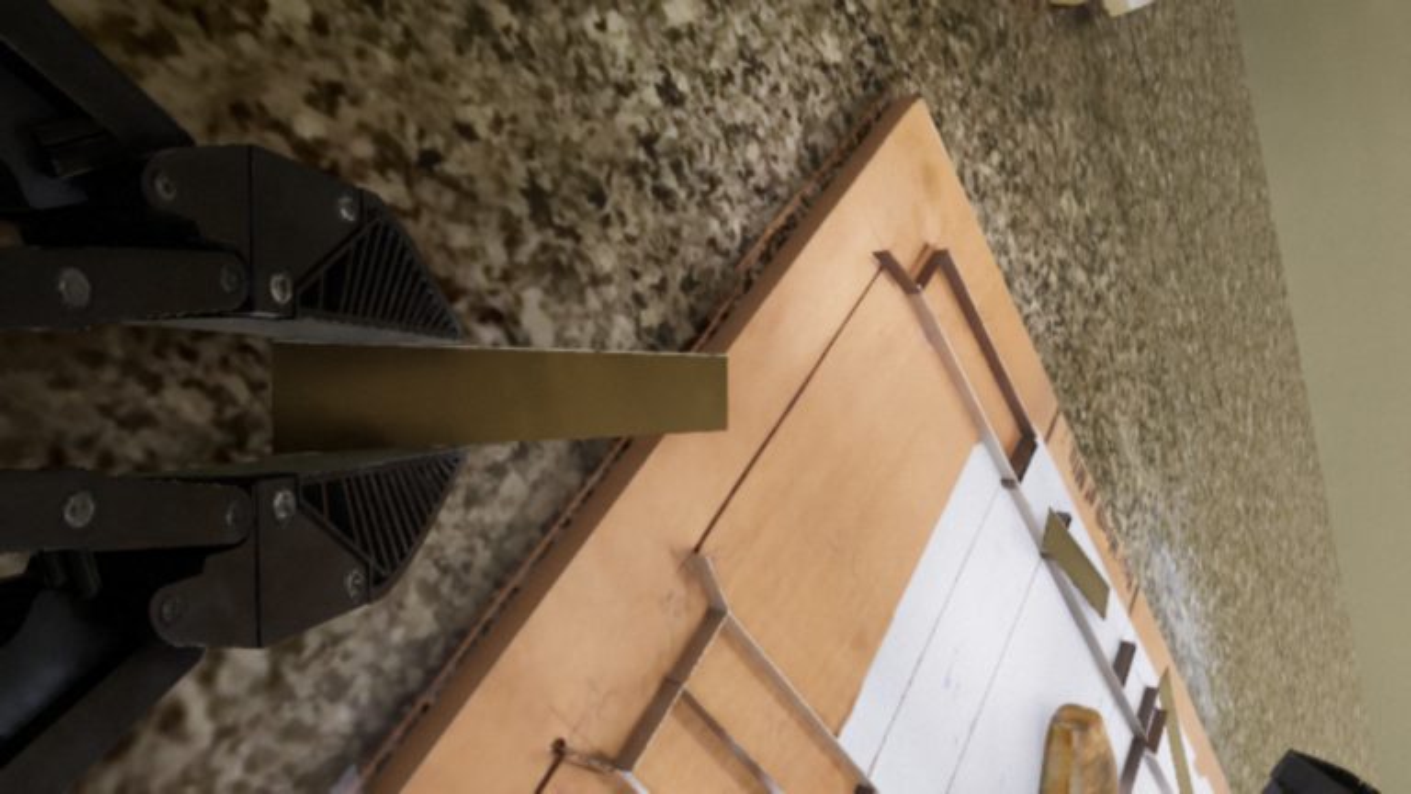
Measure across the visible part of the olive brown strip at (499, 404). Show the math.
Real span: about 2.4 cm
Edge pixels: (499, 347), (499, 442)
Span in the image = 442 - 347 = 95 px
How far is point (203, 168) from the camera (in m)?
0.11
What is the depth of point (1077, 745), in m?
0.48
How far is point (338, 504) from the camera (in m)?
0.15
